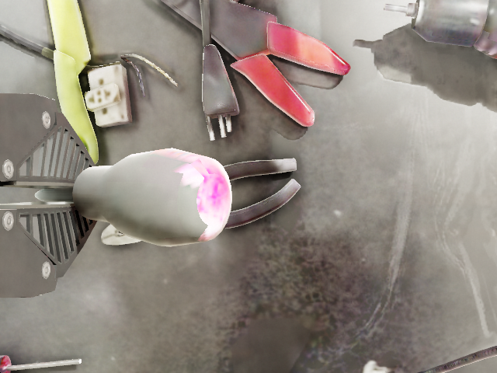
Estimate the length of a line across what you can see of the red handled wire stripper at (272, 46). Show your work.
Real size ≈ 5.2 cm
Edge pixels: (248, 79), (288, 26)
Size in the image = sqrt((288 - 248)^2 + (79 - 26)^2) = 66 px
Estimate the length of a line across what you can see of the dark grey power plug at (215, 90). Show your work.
Real size ≈ 2.6 cm
Edge pixels: (201, 94), (232, 87)
Size in the image = sqrt((232 - 201)^2 + (94 - 87)^2) = 32 px
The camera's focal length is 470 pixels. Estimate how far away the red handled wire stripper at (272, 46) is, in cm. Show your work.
Depth = focal length * real size / size in the image = 470 * 5.2 / 66 = 37.0 cm
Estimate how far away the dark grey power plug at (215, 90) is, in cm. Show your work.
Depth = focal length * real size / size in the image = 470 * 2.6 / 32 = 38.2 cm
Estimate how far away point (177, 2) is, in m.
0.39
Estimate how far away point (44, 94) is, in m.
0.41
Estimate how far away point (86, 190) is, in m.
0.16
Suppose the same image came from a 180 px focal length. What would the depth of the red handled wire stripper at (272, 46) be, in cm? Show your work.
Depth = focal length * real size / size in the image = 180 * 5.2 / 66 = 14.2 cm
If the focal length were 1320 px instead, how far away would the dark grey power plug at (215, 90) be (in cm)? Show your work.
Depth = focal length * real size / size in the image = 1320 * 2.6 / 32 = 107.2 cm
